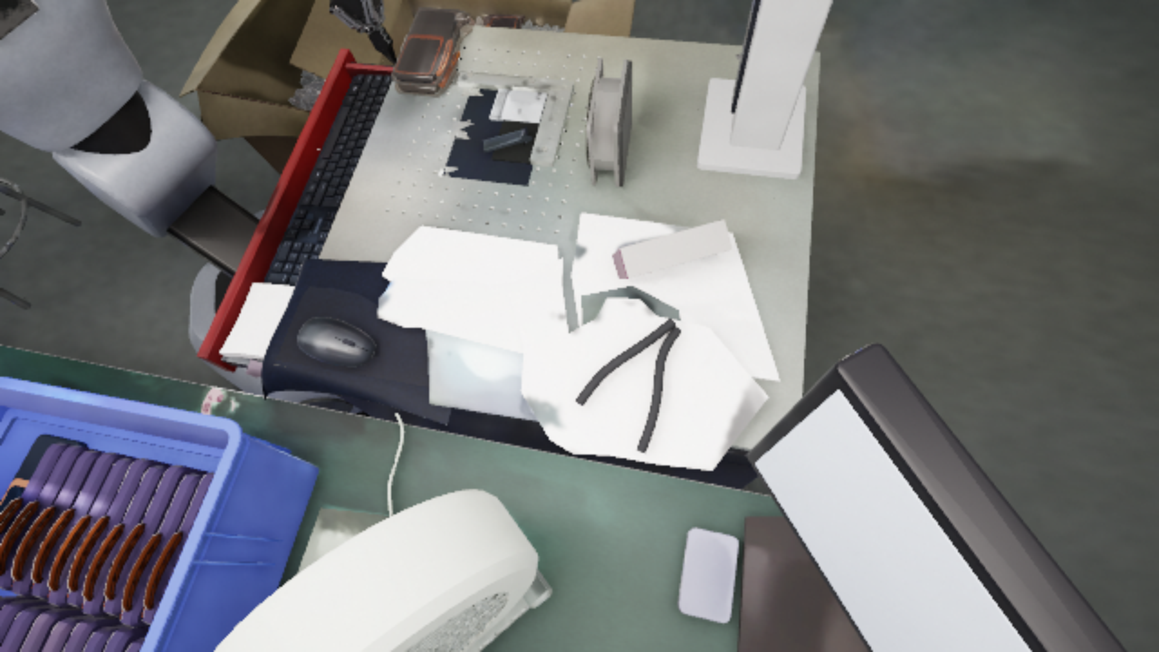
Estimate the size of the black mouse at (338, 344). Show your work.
Actual size ≈ 9.5 cm
Edge pixels: (302, 326), (370, 360)
Size in the image = √((370 - 302)² + (360 - 326)²) = 76 px
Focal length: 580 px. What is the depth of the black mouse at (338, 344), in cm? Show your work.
Depth = focal length × actual size / size in the image = 580 × 9.5 / 76 = 72.5 cm
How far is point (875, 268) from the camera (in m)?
1.585
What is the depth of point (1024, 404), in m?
1.411
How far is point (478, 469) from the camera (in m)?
0.715
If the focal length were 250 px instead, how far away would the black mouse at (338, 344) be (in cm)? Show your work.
Depth = focal length × actual size / size in the image = 250 × 9.5 / 76 = 31.2 cm
